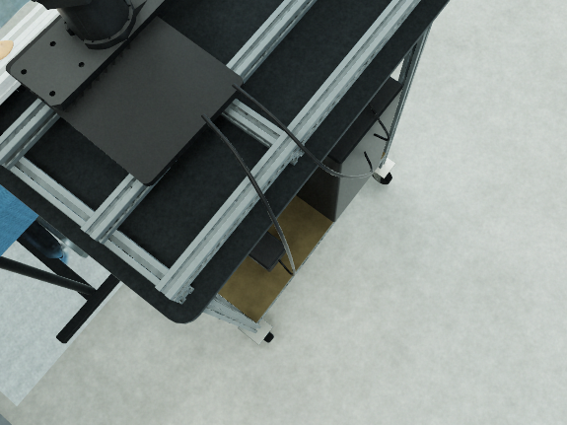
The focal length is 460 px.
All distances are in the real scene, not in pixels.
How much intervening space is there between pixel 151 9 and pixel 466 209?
2.852 feet

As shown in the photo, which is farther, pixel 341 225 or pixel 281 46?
pixel 341 225

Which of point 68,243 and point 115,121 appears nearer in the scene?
point 115,121

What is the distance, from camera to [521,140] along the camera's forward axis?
1.154m

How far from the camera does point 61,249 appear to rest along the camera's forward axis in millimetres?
1150

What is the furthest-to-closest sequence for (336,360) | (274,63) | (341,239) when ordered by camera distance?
(341,239), (336,360), (274,63)

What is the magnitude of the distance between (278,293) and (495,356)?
520 mm

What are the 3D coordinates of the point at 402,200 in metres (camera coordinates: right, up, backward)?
(0.294, 0.028, -1.129)

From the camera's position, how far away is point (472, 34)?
1258mm

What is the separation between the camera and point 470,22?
1.270 meters

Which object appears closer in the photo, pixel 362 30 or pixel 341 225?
pixel 362 30

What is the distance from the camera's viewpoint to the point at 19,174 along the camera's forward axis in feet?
1.619

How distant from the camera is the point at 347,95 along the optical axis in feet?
1.695

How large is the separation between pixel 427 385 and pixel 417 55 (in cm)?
69.9

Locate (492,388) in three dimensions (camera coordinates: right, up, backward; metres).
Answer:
(0.464, -0.390, -0.981)

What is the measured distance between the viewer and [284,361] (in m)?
1.033

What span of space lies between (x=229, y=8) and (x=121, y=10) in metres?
0.137

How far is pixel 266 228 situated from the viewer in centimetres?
47.7

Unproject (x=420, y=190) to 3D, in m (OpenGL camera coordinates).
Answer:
(0.340, 0.053, -1.133)

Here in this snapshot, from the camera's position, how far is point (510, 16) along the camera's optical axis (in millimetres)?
1267

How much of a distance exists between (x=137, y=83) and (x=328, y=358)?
0.753 metres

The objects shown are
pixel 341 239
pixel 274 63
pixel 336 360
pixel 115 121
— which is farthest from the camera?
pixel 341 239

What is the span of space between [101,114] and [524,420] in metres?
1.012
